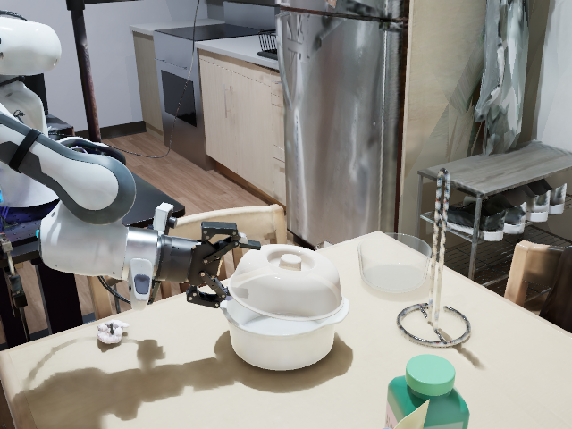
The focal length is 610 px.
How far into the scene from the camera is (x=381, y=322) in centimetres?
115.9

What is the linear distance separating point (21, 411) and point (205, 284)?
0.529m

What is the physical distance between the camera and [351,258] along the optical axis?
1.397 metres

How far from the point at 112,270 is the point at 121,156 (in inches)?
29.54

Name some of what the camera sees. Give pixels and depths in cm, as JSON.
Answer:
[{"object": "crumpled paper", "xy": [105, 339], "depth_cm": 109.2}, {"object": "metal paper towel holder", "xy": [422, 307], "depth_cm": 119.1}, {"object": "plastic dome lid", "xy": [265, 286], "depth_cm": 98.2}, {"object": "chair", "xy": [540, 265], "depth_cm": 121.1}, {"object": "clear bowl", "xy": [379, 270], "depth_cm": 122.8}]

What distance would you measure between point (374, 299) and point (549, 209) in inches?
60.52

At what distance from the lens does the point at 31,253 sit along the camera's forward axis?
4.101 feet

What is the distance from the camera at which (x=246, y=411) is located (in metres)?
0.945

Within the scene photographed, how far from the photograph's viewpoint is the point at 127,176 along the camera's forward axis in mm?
881

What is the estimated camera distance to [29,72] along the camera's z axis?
49.13 inches

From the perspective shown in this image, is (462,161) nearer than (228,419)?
No

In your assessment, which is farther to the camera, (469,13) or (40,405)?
(469,13)

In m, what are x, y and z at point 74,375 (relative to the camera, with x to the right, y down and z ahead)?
(-0.359, 0.274, 1.036)

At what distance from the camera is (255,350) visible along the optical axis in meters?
1.019

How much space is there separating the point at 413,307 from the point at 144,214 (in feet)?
2.111

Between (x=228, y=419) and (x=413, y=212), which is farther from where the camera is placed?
(x=413, y=212)

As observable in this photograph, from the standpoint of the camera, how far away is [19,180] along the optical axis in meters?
1.333

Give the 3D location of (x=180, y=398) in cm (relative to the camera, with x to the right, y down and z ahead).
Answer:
(-16.8, 29.4, 97.7)
